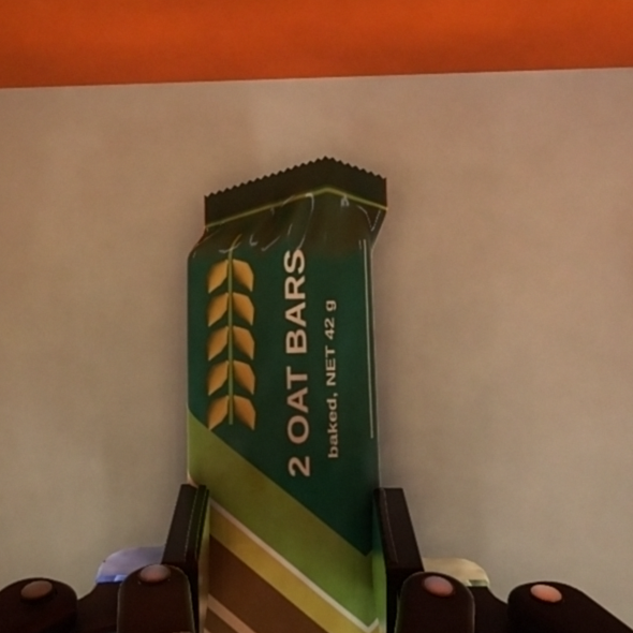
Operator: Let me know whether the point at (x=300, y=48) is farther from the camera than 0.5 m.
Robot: No
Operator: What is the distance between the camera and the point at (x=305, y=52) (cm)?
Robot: Roughly 22.7 cm
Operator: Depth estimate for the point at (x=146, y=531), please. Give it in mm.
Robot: Roughly 209 mm
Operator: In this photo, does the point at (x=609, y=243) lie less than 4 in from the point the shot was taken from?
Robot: No
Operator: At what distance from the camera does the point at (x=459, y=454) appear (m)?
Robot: Roughly 0.215 m
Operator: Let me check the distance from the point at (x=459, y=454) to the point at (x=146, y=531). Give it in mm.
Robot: Roughly 87 mm
